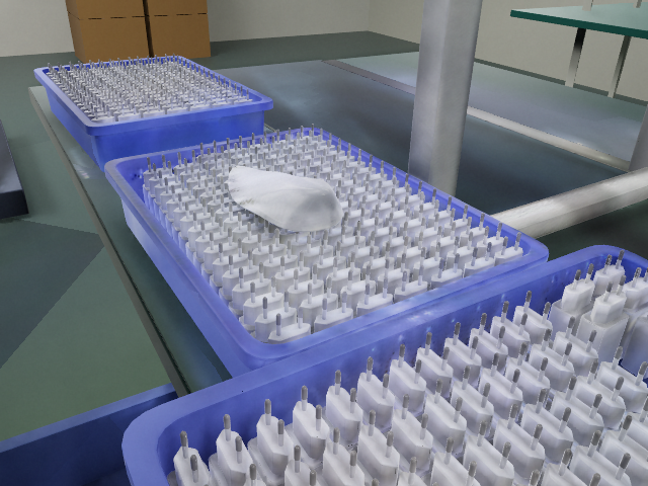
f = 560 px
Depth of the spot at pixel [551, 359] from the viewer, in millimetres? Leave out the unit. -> 407
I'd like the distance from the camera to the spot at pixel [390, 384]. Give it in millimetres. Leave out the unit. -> 401
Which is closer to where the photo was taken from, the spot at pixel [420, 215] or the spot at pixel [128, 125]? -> spot at pixel [420, 215]
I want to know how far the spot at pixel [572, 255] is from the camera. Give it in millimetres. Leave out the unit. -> 538
